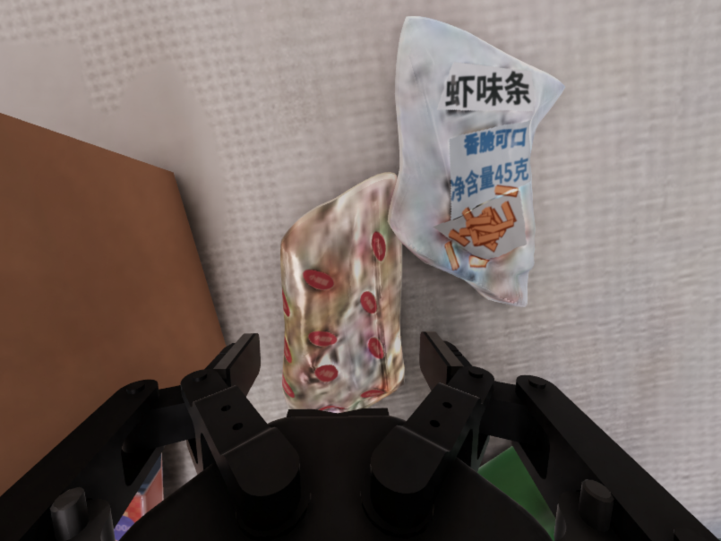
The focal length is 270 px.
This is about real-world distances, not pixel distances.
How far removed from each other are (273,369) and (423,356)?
0.130 metres

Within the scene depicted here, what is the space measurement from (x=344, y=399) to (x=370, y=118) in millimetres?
192

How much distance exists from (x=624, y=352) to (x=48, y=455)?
338 mm

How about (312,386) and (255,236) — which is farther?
(255,236)

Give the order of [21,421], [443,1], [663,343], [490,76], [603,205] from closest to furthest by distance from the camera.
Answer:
[21,421] < [490,76] < [443,1] < [603,205] < [663,343]

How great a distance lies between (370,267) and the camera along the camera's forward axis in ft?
0.580

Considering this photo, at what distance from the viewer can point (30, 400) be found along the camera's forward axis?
8.6cm

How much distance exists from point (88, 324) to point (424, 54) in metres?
0.206

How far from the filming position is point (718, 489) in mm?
274

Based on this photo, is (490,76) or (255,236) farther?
(255,236)

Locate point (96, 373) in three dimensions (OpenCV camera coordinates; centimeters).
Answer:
(-11.1, 4.2, 10.9)

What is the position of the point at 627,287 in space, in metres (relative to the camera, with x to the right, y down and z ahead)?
(0.206, 0.011, 0.226)

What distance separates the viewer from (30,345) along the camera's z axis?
8.8 centimetres

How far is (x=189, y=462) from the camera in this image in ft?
0.749

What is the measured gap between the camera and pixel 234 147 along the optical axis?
0.181m

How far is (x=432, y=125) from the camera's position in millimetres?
149

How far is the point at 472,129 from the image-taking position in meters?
0.152

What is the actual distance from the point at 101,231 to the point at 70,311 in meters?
0.039

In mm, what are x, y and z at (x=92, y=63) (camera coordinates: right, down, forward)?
(-178, -138, 163)

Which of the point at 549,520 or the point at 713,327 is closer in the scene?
the point at 549,520

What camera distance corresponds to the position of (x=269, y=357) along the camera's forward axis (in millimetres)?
215

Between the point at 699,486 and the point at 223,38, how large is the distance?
53.2cm

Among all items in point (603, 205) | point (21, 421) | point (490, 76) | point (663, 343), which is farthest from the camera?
point (663, 343)
